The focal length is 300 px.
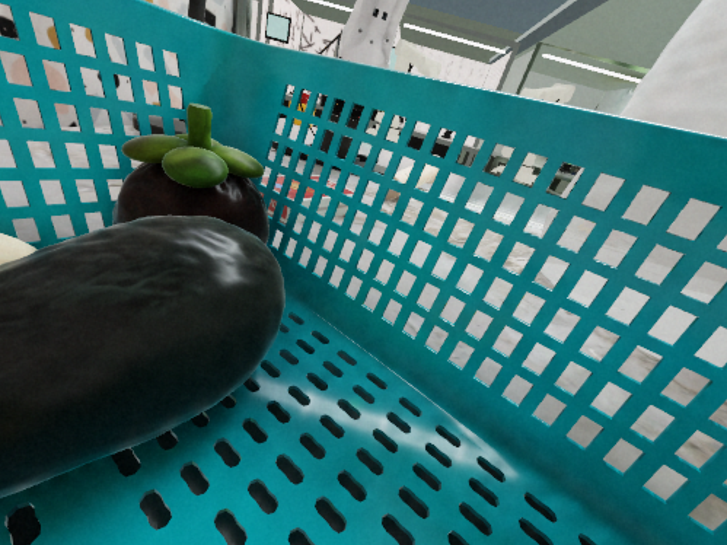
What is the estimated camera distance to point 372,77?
0.411ft

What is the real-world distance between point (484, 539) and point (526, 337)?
0.193 ft

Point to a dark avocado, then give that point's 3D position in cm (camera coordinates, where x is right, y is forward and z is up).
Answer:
(188, 338), at (-3.7, 6.2, -1.4)

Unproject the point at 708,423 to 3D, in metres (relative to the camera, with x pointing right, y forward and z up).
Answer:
(0.092, 0.085, -0.041)

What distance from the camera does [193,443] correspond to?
80 millimetres

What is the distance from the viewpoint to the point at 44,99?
10.5 cm

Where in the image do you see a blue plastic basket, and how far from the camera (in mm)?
[633,528], 93 mm

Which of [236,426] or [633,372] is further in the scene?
[633,372]

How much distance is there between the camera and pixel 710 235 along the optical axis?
0.271 ft

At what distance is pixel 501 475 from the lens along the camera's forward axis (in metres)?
0.10

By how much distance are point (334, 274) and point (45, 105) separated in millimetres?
141

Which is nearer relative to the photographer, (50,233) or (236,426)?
(236,426)

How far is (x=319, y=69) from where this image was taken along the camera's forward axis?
13.7 cm

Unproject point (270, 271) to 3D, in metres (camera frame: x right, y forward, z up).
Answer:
(-0.027, 0.085, 0.000)

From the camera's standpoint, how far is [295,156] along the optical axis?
14.8 cm

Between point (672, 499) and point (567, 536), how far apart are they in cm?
3.2

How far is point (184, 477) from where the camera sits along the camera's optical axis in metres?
0.07

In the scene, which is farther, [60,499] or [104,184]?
[104,184]

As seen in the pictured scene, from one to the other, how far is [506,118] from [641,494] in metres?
0.12
